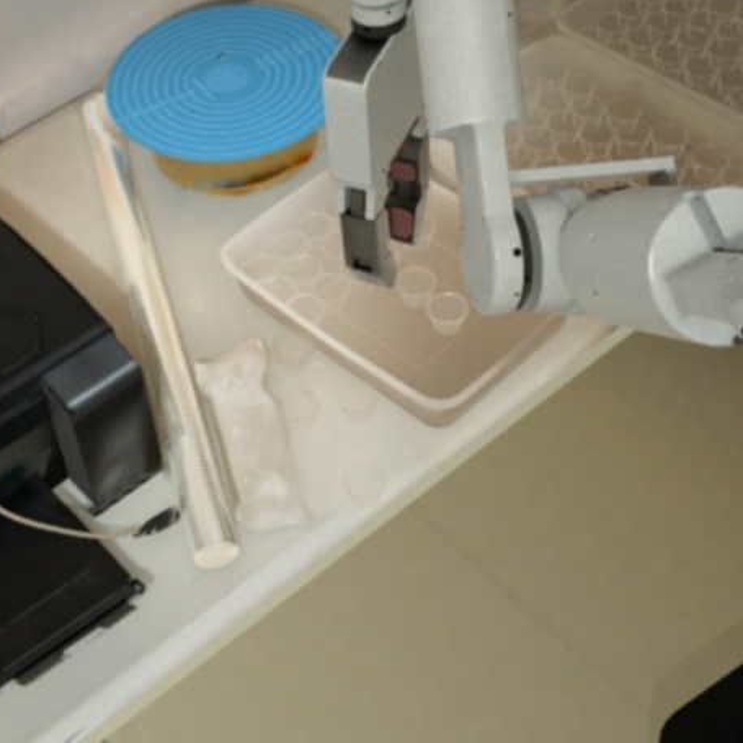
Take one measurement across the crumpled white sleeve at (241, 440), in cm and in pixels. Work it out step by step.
Physical size: about 7.0 cm
Endpoints: (219, 446), (284, 429)
Apparent size = sqrt((284 - 219)^2 + (446 - 429)^2) = 67 px
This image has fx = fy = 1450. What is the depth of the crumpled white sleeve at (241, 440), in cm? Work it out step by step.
Distance = focal length * physical size / apparent size = 1450 * 7.0 / 67 = 151.5 cm
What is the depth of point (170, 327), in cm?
159.1
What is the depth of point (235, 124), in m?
1.716
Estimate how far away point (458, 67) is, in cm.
105.0
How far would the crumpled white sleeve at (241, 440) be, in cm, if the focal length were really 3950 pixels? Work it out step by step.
Distance = focal length * physical size / apparent size = 3950 * 7.0 / 67 = 412.7 cm
